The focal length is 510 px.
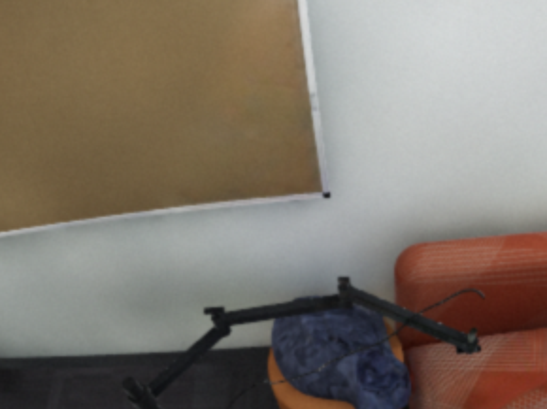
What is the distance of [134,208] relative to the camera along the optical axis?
1463mm

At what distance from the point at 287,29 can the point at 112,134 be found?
20.66 inches

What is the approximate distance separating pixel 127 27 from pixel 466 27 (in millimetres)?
733

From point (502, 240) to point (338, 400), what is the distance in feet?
2.215

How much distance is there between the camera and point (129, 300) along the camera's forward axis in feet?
5.957

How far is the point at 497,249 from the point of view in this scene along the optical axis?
51.52 inches

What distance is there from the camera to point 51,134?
50.47 inches

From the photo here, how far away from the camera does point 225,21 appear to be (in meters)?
1.052

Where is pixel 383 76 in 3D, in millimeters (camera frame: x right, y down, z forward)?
(241, -296, 1129)

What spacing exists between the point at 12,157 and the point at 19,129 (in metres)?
0.111

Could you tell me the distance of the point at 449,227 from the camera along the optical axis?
146.1cm

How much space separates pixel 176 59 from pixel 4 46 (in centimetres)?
43.6

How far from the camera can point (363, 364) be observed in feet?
4.691

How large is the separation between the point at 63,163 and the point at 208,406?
3.787 feet

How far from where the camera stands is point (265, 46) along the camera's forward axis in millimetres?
1088

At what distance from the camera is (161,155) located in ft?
4.335

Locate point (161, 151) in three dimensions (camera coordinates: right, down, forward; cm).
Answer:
(-29.2, -13.9, 131.3)

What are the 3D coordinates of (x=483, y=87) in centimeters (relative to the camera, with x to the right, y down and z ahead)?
(48.1, -28.8, 111.7)
